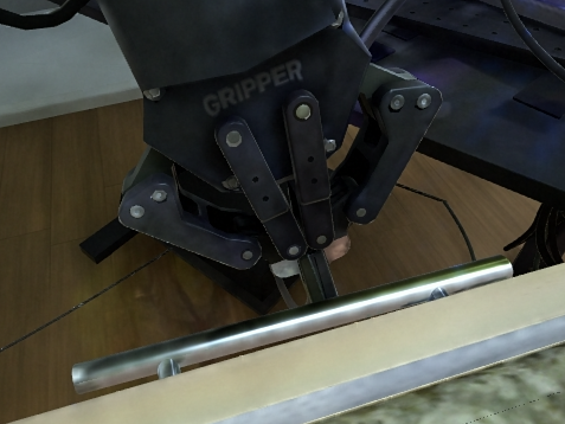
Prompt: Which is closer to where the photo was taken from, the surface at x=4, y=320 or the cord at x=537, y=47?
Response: cord at x=537, y=47

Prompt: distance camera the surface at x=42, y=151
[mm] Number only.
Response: 1493

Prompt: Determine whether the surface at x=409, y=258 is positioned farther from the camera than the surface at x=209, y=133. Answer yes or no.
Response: Yes.

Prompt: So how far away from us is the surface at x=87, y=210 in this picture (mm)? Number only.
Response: 1306

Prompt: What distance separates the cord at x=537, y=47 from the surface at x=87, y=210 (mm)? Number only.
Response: 1206

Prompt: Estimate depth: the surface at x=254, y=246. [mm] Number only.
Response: 192

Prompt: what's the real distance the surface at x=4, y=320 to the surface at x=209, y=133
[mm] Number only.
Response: 1119

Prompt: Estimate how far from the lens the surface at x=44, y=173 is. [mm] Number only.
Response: 1417

